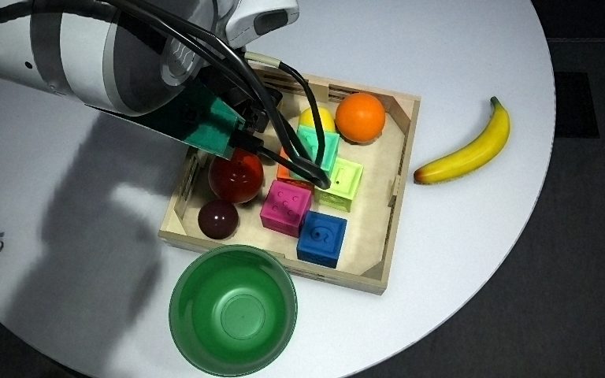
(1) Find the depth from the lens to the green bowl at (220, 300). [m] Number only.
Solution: 0.679
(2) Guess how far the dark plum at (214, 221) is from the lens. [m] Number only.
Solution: 0.667
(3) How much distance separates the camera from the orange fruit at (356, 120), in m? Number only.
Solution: 0.701
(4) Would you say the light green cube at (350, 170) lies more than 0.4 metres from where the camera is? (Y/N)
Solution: Y
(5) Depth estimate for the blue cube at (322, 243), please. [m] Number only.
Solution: 0.653
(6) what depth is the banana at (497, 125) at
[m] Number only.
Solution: 0.733
